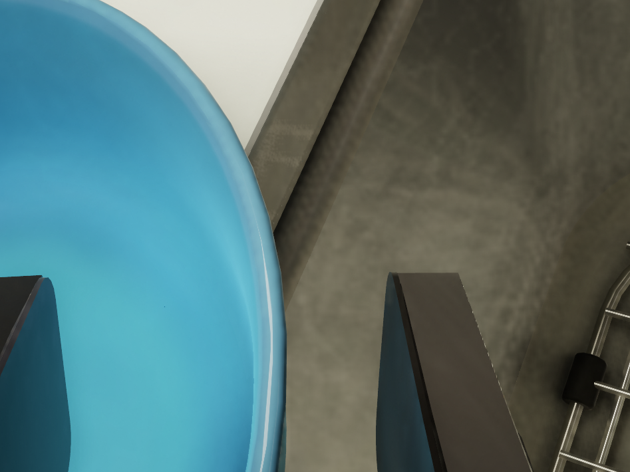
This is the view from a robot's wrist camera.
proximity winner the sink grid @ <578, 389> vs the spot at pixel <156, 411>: spot at pixel <156, 411>
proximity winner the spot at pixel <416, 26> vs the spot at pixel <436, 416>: spot at pixel <436, 416>
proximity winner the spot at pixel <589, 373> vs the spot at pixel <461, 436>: spot at pixel <461, 436>
